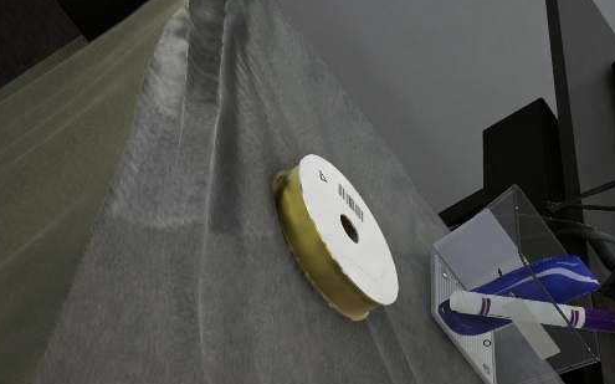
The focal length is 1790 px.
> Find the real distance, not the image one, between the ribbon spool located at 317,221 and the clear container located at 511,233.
around 7.6 in
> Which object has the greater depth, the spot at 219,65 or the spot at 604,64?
the spot at 604,64
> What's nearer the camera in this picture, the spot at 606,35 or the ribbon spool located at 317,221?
the ribbon spool located at 317,221
